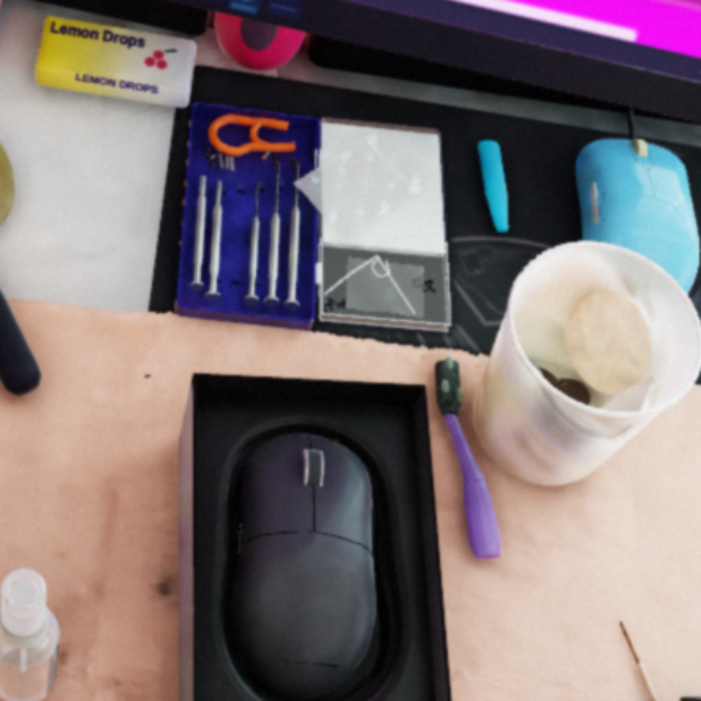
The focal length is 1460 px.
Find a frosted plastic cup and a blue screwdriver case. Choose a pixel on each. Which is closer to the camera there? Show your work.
Frosted plastic cup: at (608, 328), depth ≈ 70.7 cm
Blue screwdriver case: at (234, 220), depth ≈ 78.3 cm
Depths: 70.7 < 78.3
Closer: frosted plastic cup
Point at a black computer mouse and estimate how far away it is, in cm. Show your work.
Position in the image: (296, 545)
Edges: (235, 567), (374, 567)
Size in pixels = 374 - 235 = 139 px
Actual size ≈ 6.1 cm
Distance from the camera = focal length · actual size / size in pixels = 1460 · 6.1 / 139 = 64.1 cm
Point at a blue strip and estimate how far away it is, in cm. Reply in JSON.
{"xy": [491, 173], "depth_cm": 81.7}
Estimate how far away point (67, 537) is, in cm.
68.9
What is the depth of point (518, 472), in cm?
73.3
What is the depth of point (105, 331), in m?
0.74
